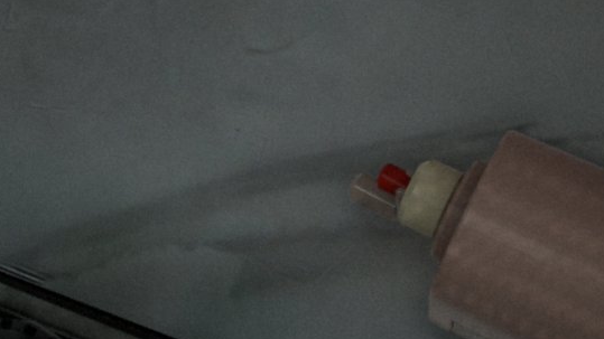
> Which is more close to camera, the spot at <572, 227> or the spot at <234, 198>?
The spot at <572, 227>
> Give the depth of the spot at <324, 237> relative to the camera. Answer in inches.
About 10.6 inches
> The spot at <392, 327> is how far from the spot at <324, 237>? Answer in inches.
About 1.7 inches
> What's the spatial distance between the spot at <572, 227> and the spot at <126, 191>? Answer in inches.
About 7.4 inches
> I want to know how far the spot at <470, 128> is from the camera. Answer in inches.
About 10.8 inches
